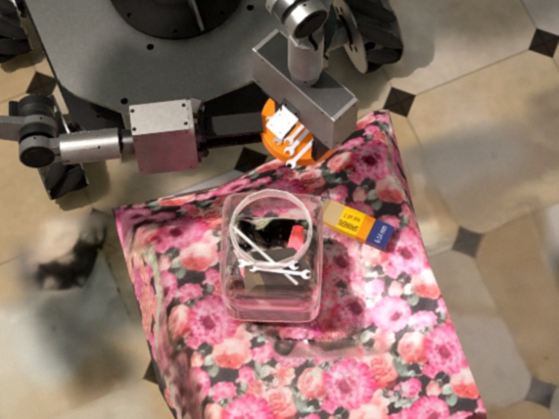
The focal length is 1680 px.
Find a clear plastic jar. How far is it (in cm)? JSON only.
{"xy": [240, 281], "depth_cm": 223.1}
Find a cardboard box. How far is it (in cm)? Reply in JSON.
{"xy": [349, 221], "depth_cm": 243.8}
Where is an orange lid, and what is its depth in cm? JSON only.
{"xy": [270, 109], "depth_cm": 228.5}
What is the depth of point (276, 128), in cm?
211.9
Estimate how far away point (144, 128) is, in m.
2.212
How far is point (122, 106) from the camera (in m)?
2.856
